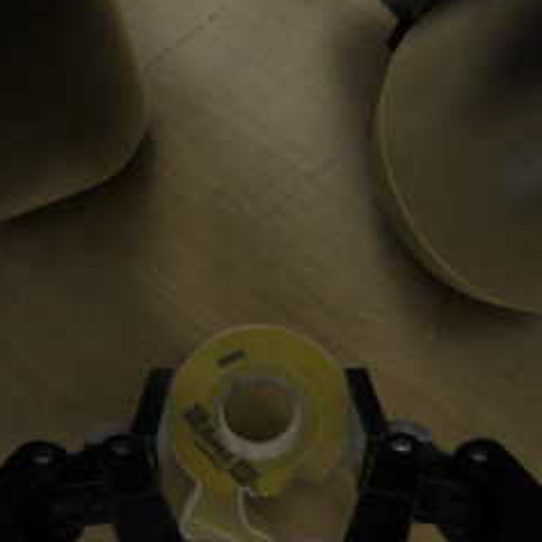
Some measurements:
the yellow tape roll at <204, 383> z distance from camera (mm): 158
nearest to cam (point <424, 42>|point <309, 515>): point <424, 42>
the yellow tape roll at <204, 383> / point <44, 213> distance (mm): 117
